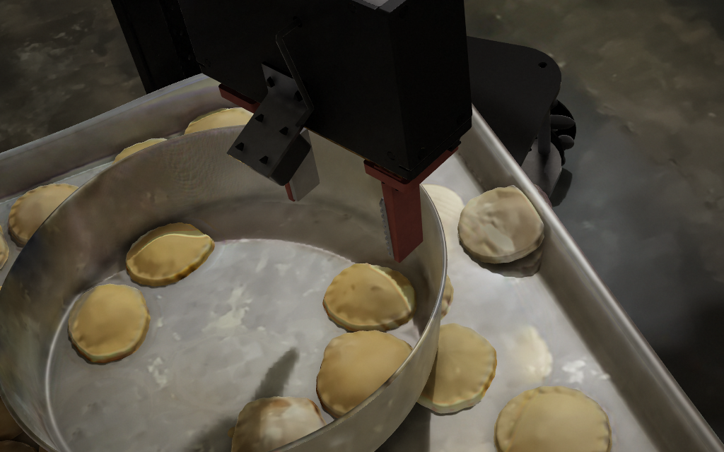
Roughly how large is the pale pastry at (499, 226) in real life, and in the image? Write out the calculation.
Real size ≈ 4.9 cm
Edges: (463, 245), (535, 209)
Size in pixels = √((535 − 463)² + (245 − 209)²) = 80 px
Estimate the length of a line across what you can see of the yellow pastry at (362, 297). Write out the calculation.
Real size ≈ 5.4 cm
Edges: (323, 297), (416, 297)
Size in pixels = 416 − 323 = 93 px
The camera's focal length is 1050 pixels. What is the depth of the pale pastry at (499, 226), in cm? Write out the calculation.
Depth = focal length × real size / size in pixels = 1050 × 4.9 / 80 = 64.3 cm
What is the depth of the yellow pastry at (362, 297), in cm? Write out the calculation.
Depth = focal length × real size / size in pixels = 1050 × 5.4 / 93 = 61.0 cm
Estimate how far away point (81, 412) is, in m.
0.581
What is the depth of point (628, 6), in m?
2.071
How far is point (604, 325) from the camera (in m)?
0.577
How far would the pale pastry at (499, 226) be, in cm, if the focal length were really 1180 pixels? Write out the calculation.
Depth = focal length × real size / size in pixels = 1180 × 4.9 / 80 = 72.3 cm
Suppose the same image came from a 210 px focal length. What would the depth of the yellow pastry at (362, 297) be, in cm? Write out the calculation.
Depth = focal length × real size / size in pixels = 210 × 5.4 / 93 = 12.2 cm
